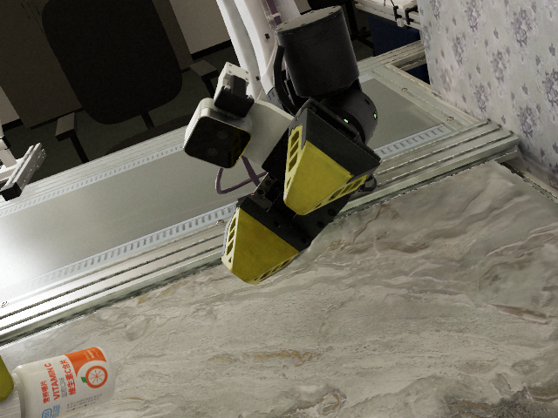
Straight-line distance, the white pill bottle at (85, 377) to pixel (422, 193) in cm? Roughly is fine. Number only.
48
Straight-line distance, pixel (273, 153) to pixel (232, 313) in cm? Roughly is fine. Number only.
27
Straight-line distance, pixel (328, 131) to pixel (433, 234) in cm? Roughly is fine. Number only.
33
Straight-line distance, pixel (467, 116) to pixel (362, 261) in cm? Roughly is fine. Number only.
38
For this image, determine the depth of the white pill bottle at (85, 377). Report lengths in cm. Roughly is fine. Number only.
37
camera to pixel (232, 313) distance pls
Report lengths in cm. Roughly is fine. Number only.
60
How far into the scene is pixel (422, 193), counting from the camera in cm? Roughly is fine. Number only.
69
